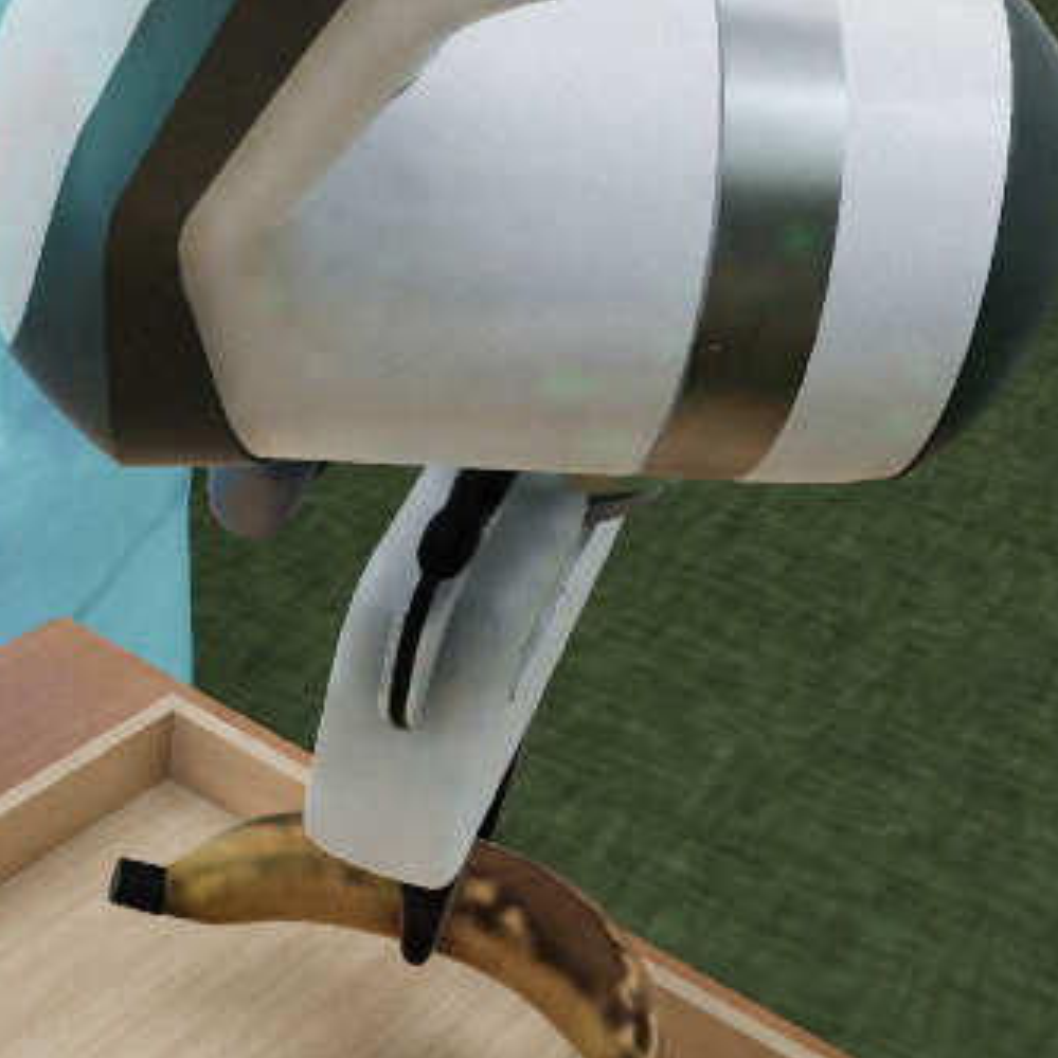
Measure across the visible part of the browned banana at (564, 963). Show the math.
Physical size ~ 3.3 cm
Endpoints: (531, 1006), (606, 912)
Apparent size = sqrt((606 - 531)**2 + (1006 - 912)**2) = 120 px
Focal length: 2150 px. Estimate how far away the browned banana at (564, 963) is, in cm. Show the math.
Distance from the camera = focal length * physical size / apparent size = 2150 * 3.3 / 120 = 59.1 cm
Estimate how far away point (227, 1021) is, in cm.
65.4
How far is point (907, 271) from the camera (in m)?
0.33
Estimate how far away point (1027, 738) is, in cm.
165.5
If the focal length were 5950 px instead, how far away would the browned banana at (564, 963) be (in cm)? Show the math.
Distance from the camera = focal length * physical size / apparent size = 5950 * 3.3 / 120 = 163.6 cm
